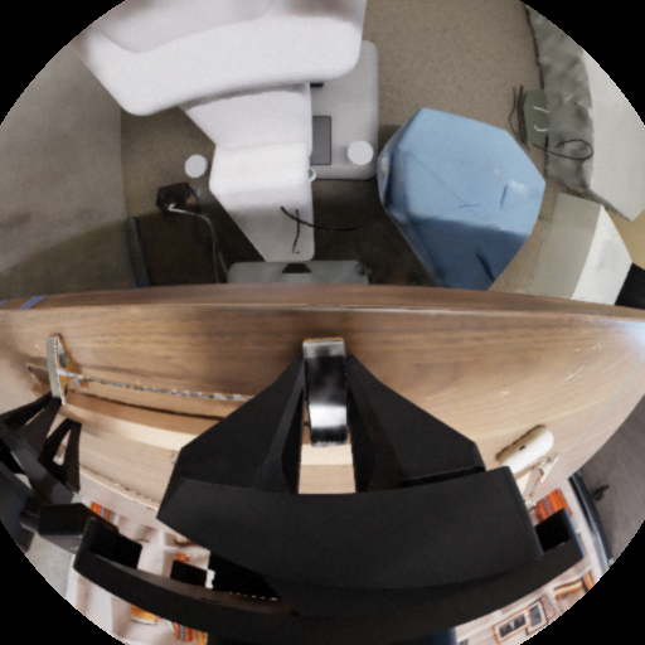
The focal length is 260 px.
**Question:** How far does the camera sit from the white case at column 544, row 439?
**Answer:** 158 mm

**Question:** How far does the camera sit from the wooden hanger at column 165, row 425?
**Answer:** 137 mm

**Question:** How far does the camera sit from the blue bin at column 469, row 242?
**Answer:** 507 mm

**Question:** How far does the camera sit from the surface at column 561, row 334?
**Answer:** 117 mm

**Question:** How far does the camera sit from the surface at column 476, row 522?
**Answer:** 30 mm

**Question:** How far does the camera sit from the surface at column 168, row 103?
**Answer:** 203 mm

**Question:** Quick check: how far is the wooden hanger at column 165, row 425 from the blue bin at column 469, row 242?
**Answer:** 621 mm

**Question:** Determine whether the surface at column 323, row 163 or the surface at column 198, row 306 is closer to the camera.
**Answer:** The surface at column 198, row 306

